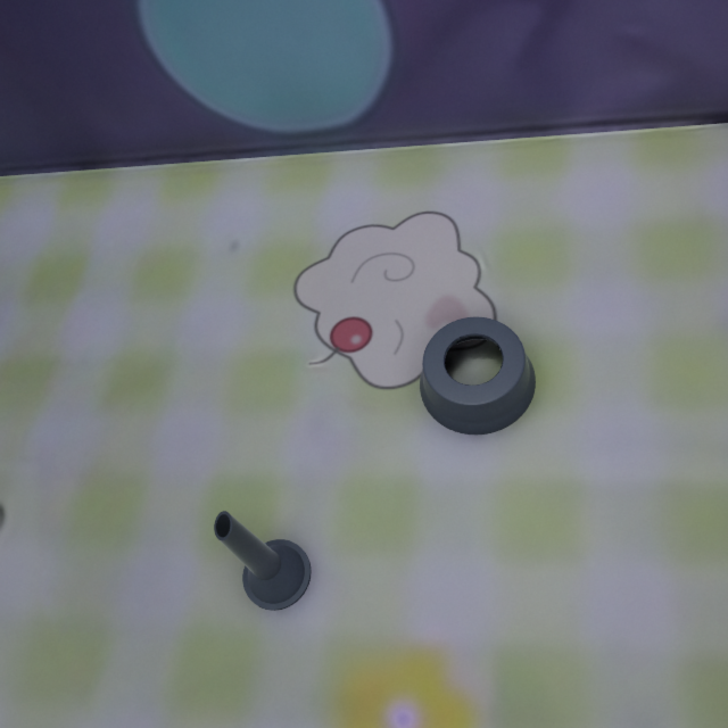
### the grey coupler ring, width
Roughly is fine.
4 cm.

